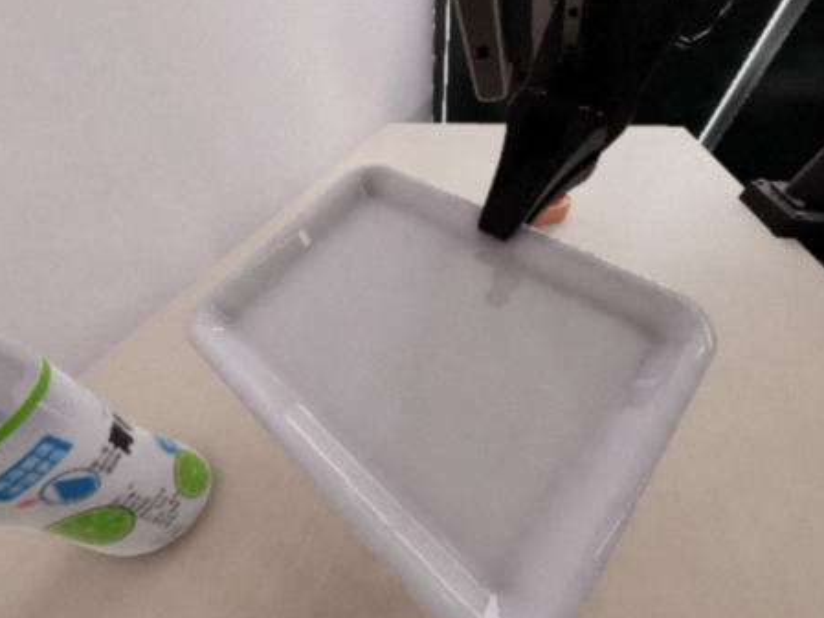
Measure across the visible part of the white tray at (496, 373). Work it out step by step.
Physical size ≈ 26.0 cm
Edges: (211, 286), (634, 507)
Size in the image = √((634 - 211)² + (507 - 286)²) = 477 px
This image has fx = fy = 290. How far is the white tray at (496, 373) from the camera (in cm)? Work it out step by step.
Distance from the camera = focal length × physical size / size in the image = 290 × 26.0 / 477 = 15.8 cm
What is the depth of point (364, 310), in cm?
19.2
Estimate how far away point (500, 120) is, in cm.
125.0
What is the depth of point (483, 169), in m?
0.593
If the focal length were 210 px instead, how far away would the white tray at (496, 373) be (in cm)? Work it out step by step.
Distance from the camera = focal length × physical size / size in the image = 210 × 26.0 / 477 = 11.4 cm
